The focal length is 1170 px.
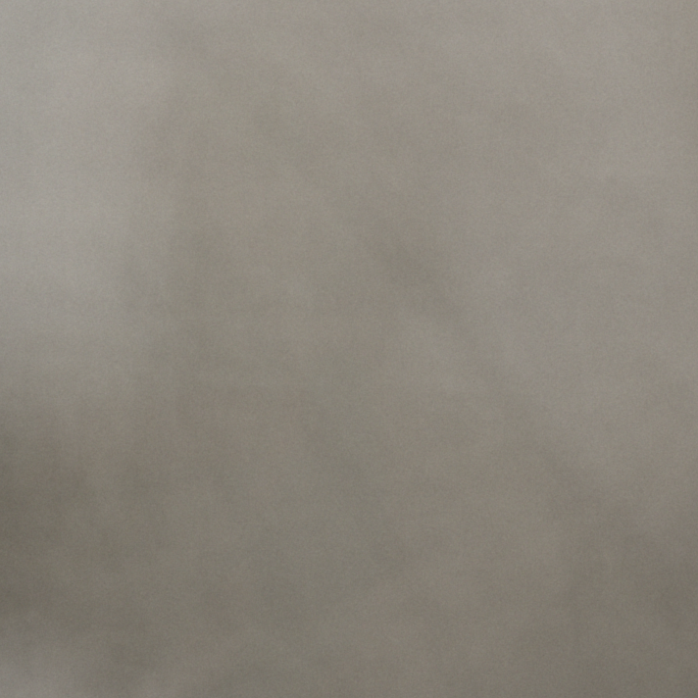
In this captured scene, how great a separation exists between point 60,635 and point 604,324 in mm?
114

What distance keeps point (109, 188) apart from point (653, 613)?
127mm

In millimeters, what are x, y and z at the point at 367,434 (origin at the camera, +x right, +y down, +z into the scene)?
(3, 16, 214)

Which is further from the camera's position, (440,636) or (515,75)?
(515,75)

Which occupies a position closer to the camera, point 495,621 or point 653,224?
point 495,621

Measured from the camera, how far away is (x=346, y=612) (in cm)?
20.5

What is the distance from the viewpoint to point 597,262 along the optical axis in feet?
0.737

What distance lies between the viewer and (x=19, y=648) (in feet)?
0.660

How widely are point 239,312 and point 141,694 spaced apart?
7.1 cm

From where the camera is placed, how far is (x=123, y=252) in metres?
0.223

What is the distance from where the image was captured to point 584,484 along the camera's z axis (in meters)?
0.212

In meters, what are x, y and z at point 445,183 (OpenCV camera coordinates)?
(0.019, -0.032, 0.228)

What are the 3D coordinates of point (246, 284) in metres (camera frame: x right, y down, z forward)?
(-0.020, -0.012, 0.221)

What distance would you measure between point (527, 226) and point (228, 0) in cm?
7.8

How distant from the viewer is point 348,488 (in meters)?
0.211

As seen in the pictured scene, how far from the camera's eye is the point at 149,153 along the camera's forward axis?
9.00 inches

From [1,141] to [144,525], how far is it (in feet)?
0.270

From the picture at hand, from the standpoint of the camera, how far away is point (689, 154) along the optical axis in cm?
23.2

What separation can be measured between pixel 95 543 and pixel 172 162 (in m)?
0.075

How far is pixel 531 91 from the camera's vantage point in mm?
235
